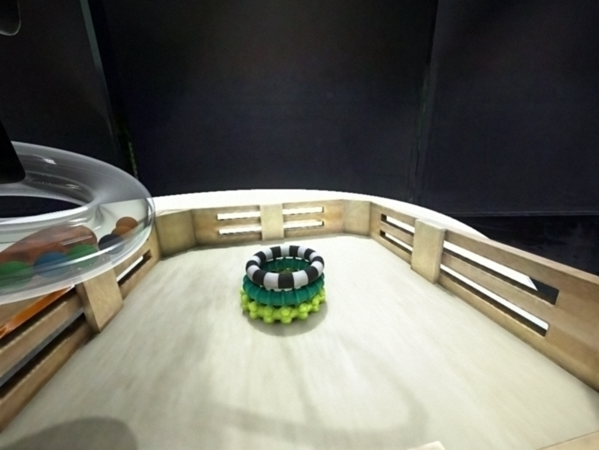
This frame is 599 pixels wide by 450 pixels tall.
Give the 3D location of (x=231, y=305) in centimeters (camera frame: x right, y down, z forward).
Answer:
(-5.3, 6.3, 17.8)

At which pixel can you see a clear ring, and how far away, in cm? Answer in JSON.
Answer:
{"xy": [55, 239], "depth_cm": 6.0}

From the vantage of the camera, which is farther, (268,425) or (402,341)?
(402,341)

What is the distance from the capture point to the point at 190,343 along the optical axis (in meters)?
0.142

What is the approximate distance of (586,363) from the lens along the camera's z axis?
0.109m

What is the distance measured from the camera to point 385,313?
164 mm

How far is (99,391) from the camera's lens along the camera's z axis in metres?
0.114

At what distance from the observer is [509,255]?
0.138m

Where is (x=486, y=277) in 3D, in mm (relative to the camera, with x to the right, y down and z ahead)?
(127, 35, 154)

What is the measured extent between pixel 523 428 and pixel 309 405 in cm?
8.8

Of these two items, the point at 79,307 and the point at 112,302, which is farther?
the point at 112,302

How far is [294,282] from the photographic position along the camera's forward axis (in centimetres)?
15.0

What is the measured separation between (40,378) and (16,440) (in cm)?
2.8

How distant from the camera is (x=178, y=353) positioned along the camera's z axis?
0.443ft

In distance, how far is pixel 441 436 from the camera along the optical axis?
91mm

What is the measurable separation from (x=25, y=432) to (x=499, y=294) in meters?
0.255

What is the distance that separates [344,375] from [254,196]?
0.636 meters

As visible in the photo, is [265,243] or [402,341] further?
[265,243]

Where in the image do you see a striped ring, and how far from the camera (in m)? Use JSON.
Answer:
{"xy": [295, 278], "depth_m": 0.150}
